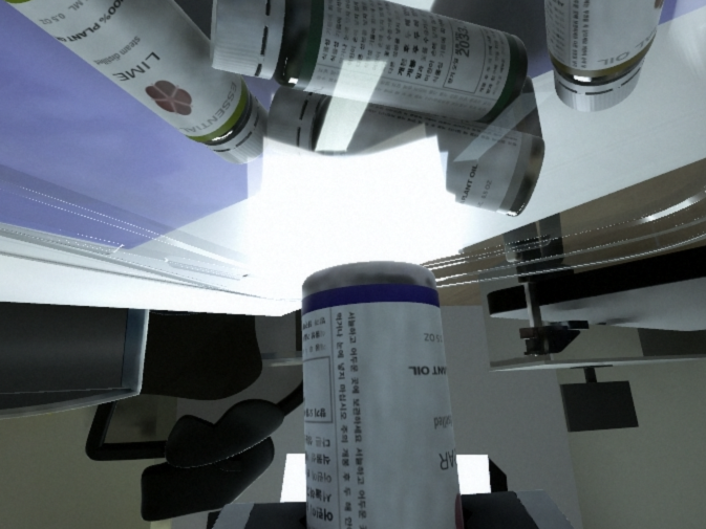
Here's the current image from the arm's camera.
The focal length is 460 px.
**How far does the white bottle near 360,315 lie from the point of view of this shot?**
about 6.8cm

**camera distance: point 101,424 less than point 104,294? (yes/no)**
no

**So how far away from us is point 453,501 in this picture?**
about 6.6cm

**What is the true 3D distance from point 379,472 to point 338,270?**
about 2.9cm

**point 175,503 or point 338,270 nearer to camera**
point 338,270

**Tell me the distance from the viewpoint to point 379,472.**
about 6.2cm

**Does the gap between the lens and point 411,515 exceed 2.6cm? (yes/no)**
yes

